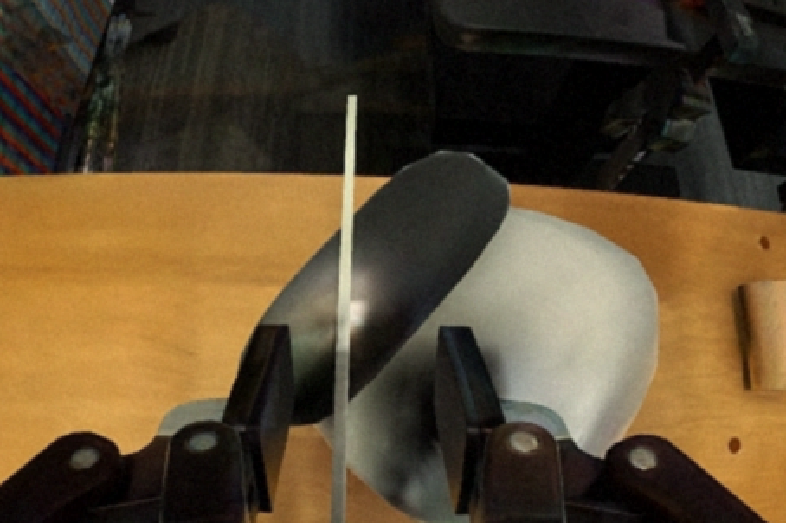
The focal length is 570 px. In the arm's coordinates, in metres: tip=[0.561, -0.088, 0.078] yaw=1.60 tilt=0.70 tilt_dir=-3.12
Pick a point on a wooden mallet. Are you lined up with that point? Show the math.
Wooden mallet: at (781, 324)
Where the gripper would land if lowered straight down: (364, 372)
Error right in the picture ~ 0.235 m
Error up in the picture ~ 0.031 m
Picture right, in the arm's axes = (cos(yaw), sin(yaw)) = (cos(1.60), sin(1.60)) = (-0.029, 1.000)
Picture up, in the arm's axes = (-sin(yaw), cos(yaw)) = (-1.000, -0.029)
Move = error right * picture right + error up * picture up = 0.235 * (-0.029, 1.000) + 0.031 * (-1.000, -0.029) = (-0.038, 0.234) m
Target = tip + move = (0.561, -0.088) + (-0.038, 0.234) = (0.523, 0.146) m
Distance to move = sqrt((-0.038)**2 + 0.234**2) = 0.237 m
Lined up (within 0.02 m)? 0.237 >= 0.02, so no
